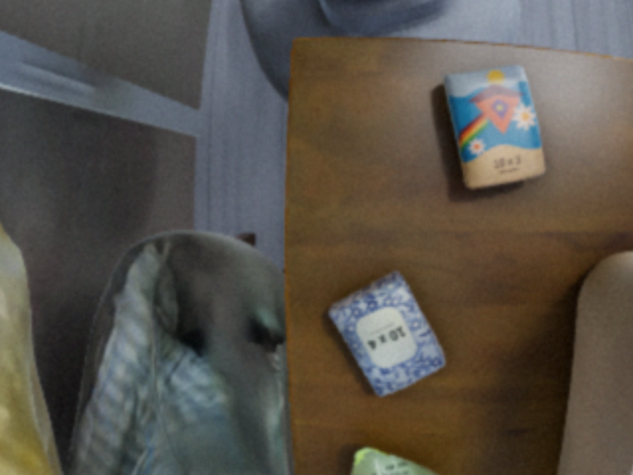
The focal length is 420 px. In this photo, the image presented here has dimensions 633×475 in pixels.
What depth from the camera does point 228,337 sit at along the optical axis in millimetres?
366

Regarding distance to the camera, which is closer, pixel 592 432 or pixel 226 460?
pixel 592 432

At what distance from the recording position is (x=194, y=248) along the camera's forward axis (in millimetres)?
411

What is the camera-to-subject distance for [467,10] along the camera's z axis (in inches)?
25.57

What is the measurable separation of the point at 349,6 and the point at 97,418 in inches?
26.54

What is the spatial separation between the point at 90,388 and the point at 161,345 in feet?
0.330

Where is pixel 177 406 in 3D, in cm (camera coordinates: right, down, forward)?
(-16.5, 19.7, 44.6)

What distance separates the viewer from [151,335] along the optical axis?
0.419 metres

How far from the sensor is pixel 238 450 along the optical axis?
1.262ft

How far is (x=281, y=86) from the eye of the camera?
2.440 ft

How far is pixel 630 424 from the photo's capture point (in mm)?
146

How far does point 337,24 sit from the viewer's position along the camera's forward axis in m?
0.661

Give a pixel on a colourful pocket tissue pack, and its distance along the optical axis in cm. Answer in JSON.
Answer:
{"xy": [485, 121], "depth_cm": 21.2}

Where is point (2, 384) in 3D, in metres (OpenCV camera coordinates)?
(-0.158, 0.077, 0.162)

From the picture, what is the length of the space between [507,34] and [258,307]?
684 mm

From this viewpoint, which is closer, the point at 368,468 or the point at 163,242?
the point at 368,468

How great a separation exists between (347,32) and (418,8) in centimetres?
13.4

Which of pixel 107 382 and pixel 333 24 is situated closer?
pixel 107 382
